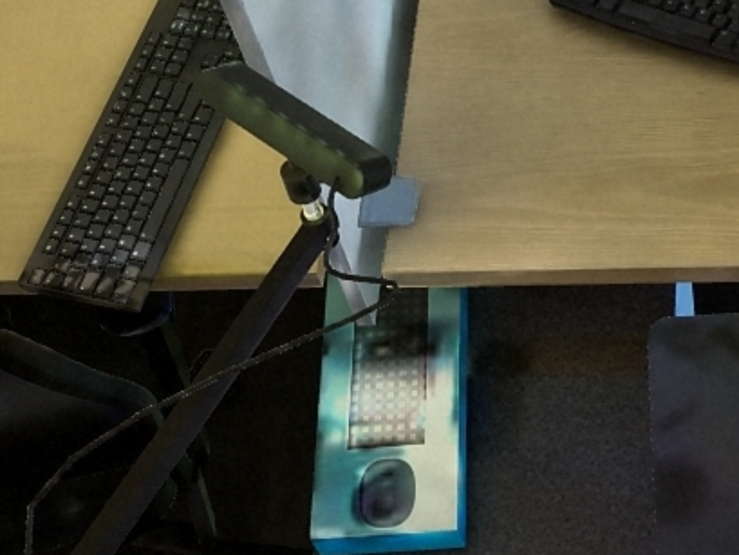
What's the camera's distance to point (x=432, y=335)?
1.70 metres

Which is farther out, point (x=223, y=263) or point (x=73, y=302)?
Point (x=73, y=302)

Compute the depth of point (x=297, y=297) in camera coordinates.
2.54 metres

